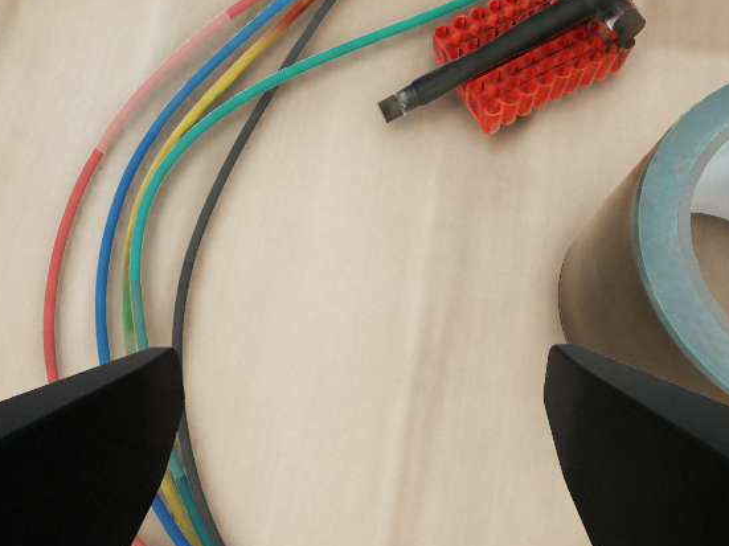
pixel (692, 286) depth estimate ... 132mm
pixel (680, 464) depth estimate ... 50mm
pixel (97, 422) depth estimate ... 64mm
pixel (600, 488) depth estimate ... 65mm
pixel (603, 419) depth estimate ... 65mm
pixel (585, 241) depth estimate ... 187mm
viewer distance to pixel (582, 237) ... 194mm
